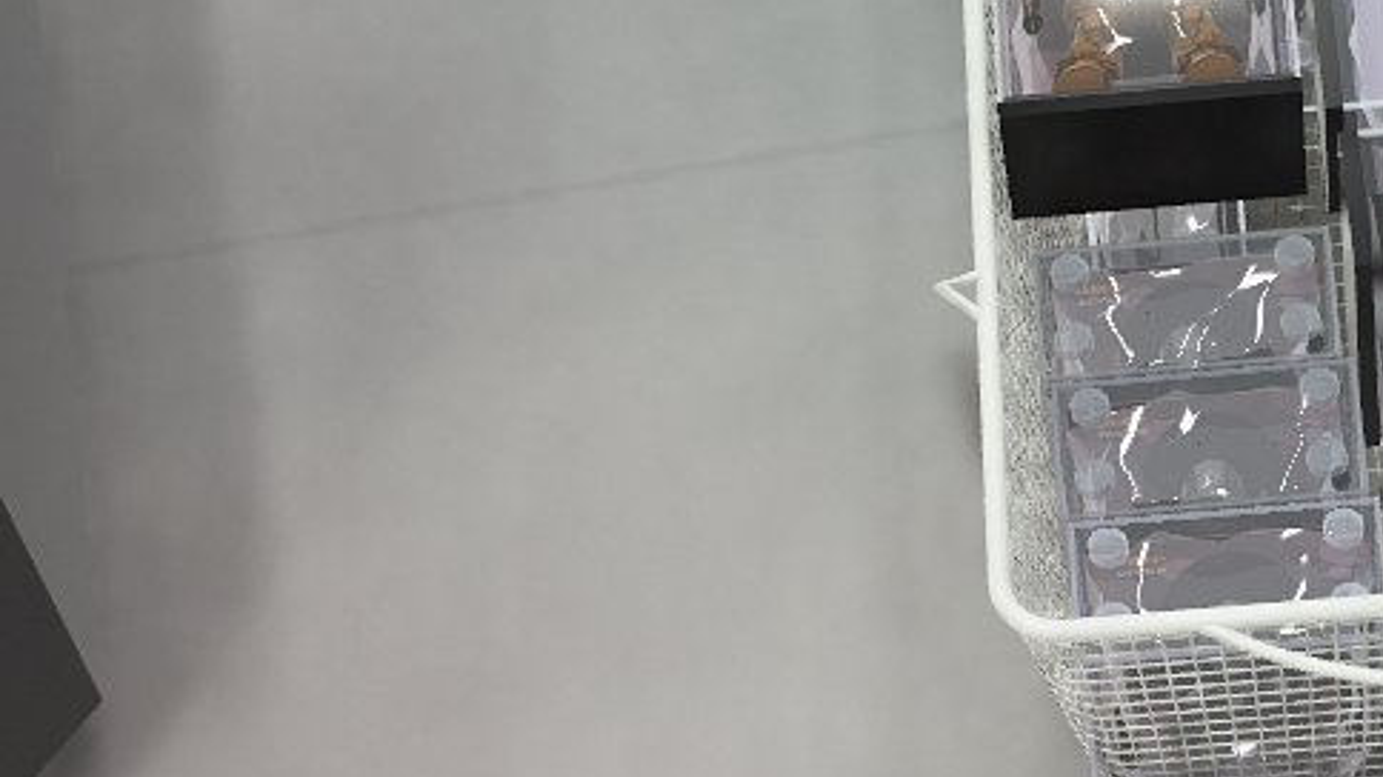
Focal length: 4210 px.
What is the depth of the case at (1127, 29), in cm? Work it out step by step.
Actual span ≈ 8.4 cm
Edges: (994, 37), (1293, 20)
Span in pixels = √((1293 − 994)² + (37 − 20)²) = 299 px
Distance = focal length × actual span / span in pixels = 4210 × 8.4 / 299 = 118.3 cm
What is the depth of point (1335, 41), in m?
1.151
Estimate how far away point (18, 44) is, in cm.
132.3
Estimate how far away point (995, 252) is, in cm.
114.9
